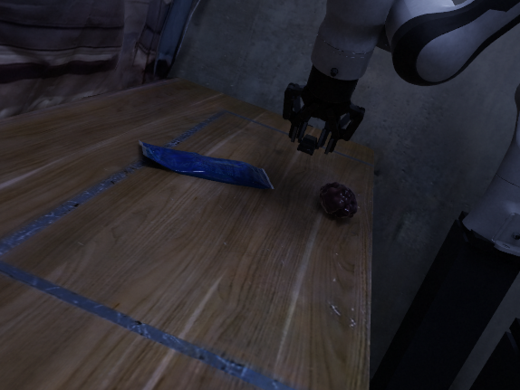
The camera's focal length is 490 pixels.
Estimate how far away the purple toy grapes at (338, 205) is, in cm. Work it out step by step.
True size ≈ 7.7 cm
Endpoints: (338, 182), (338, 218)
Size in pixels = 218 - 182 = 36 px
Distance from the camera = focal length × true size / size in pixels = 490 × 7.7 / 36 = 104.8 cm
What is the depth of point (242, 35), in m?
1.678
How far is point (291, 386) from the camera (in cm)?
52.5
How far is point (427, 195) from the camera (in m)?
1.687
